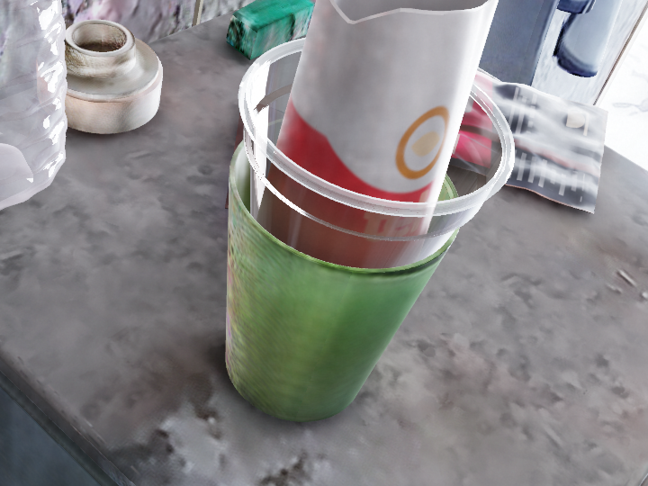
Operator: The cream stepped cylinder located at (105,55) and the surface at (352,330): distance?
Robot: Around 18.0cm
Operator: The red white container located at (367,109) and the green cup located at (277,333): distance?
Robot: Around 7.6cm
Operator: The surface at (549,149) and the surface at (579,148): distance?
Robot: Around 1.8cm
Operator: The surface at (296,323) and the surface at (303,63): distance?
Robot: Around 7.3cm
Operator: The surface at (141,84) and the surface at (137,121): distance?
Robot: Around 1.7cm
